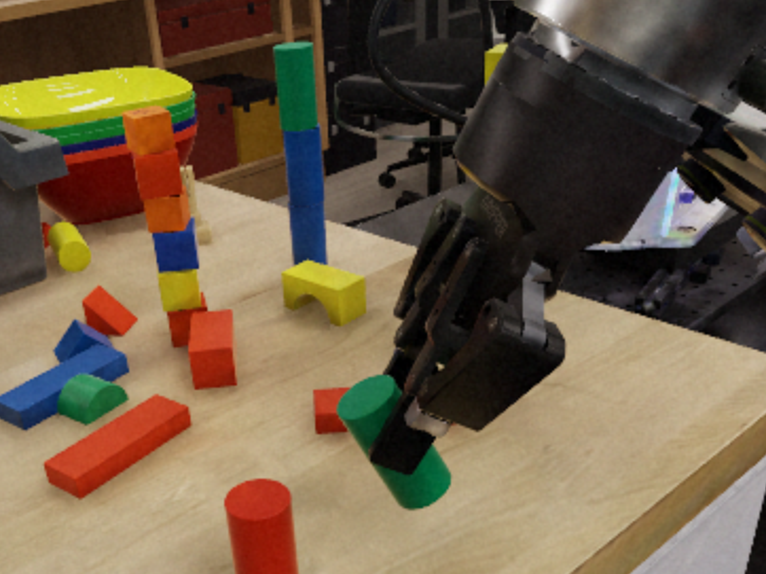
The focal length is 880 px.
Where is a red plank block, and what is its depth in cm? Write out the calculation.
Pixel: (123, 452)
Endpoints: (55, 486), (179, 402)
Size in pixels = √((179 - 55)² + (486 - 402)²) = 150 px
True size ≈ 9.2 cm
Depth = focal length · true size / size in pixels = 880 · 9.2 / 150 = 54.0 cm
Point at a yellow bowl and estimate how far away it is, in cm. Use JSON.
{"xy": [5, 104], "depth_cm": 94.3}
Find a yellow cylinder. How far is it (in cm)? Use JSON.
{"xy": [64, 242], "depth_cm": 77.9}
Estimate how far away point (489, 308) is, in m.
0.317
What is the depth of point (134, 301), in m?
0.725
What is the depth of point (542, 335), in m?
0.305
